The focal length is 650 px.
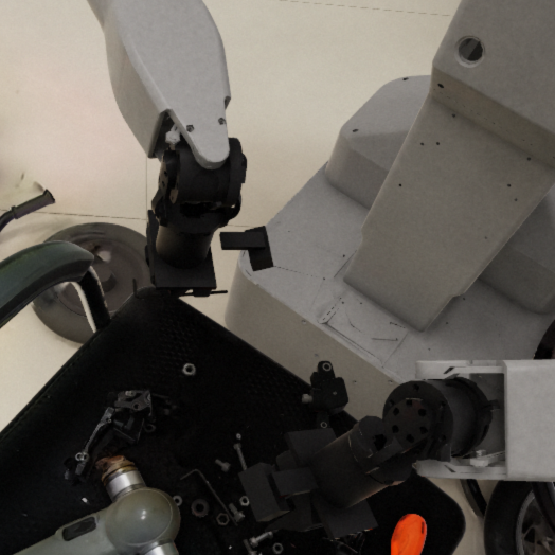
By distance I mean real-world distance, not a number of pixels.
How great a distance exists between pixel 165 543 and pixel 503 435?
12.85 inches

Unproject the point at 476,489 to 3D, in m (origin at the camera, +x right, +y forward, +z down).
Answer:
(0.360, 1.201, 0.390)

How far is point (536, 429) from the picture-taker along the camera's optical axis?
50.1 centimetres

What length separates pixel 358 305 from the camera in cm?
112.9

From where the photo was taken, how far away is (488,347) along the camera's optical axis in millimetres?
1133

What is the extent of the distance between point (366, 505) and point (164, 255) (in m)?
0.323

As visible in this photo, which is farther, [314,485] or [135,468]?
[135,468]

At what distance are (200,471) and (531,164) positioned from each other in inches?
20.78

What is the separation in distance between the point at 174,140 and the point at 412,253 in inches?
21.21

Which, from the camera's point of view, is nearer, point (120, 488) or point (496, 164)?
point (120, 488)

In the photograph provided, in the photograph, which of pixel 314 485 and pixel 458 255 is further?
pixel 458 255

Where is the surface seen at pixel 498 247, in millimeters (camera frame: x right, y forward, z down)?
(293, 932, -36)

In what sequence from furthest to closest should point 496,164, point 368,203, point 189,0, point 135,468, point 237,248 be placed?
point 368,203 → point 496,164 → point 237,248 → point 135,468 → point 189,0

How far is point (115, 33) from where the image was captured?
59.3 centimetres

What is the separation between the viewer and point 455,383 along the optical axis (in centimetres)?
53.2

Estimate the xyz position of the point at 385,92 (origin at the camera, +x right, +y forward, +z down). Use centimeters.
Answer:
(18.9, 127.3, -33.0)

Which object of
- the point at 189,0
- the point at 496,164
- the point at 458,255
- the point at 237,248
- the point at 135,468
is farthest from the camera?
the point at 458,255

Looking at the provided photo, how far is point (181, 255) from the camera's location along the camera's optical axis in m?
0.677

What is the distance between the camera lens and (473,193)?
0.899 m

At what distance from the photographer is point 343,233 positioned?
1.214 m

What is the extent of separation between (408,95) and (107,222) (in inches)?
24.93

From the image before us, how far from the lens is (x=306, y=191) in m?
1.256

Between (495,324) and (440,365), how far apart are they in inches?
26.94
